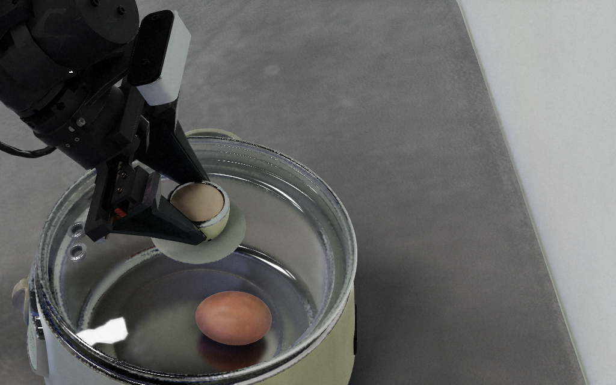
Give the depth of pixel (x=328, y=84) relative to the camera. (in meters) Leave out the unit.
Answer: 1.40
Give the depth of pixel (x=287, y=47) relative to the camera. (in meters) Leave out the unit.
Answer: 1.44
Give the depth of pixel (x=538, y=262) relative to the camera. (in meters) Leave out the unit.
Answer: 1.25
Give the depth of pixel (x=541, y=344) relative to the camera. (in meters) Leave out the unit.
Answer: 1.19
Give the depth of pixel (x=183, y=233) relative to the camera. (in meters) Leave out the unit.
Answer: 1.01
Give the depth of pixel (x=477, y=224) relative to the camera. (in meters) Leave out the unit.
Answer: 1.28
